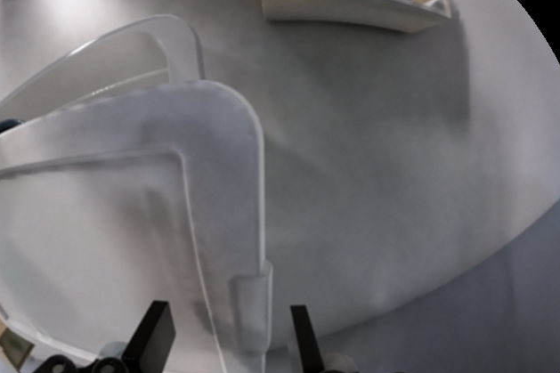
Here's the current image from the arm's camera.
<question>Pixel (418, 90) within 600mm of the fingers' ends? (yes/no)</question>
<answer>Yes.</answer>
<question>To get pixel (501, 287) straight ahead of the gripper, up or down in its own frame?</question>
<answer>Move the gripper down.</answer>
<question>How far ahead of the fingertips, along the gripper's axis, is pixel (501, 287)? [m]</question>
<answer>Approx. 0.068m.</answer>
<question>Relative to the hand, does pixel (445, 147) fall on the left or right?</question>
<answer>Right, no doubt.</answer>
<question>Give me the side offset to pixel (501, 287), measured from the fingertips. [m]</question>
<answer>0.353m to the right or so.</answer>
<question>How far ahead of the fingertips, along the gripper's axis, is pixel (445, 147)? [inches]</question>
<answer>Something like 4.2in.</answer>
